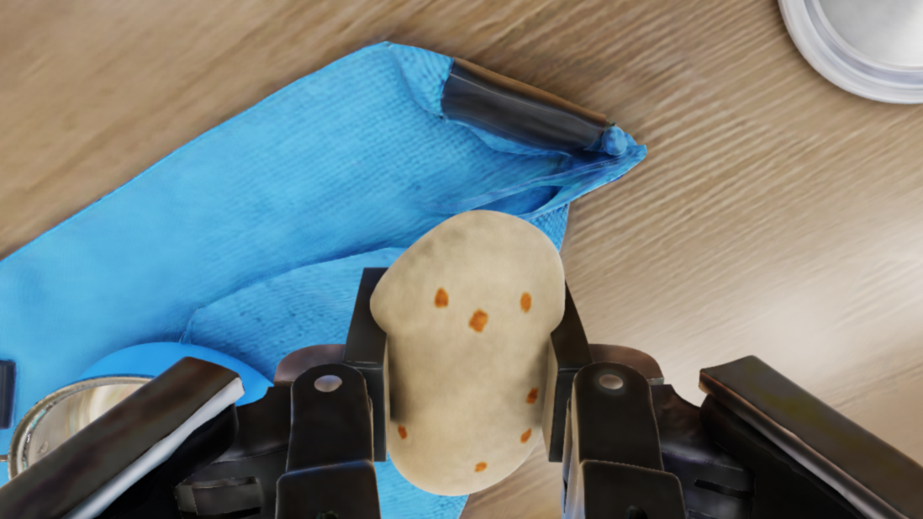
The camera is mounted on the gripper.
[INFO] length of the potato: 2.1 inches
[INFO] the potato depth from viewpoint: 4.6 inches
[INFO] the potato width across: 1.1 inches
